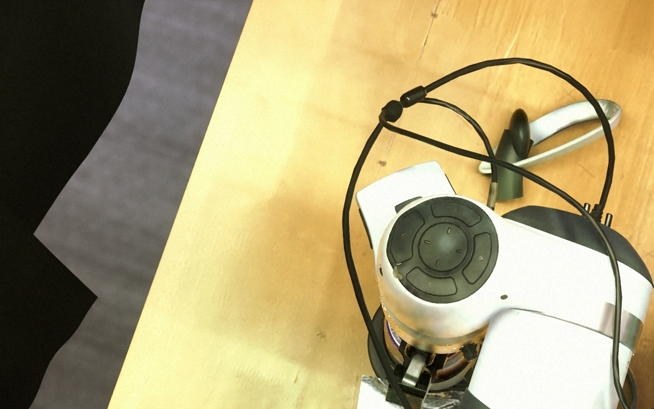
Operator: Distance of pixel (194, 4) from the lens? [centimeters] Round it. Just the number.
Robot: 285
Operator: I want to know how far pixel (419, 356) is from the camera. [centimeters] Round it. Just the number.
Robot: 167
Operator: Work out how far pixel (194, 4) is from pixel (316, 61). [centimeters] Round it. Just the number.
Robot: 93
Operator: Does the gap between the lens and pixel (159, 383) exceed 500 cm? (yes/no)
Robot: no
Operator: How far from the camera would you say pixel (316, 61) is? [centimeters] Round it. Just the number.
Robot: 194
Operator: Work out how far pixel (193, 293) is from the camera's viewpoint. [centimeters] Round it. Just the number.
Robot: 191
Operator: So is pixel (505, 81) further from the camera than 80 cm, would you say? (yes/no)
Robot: yes
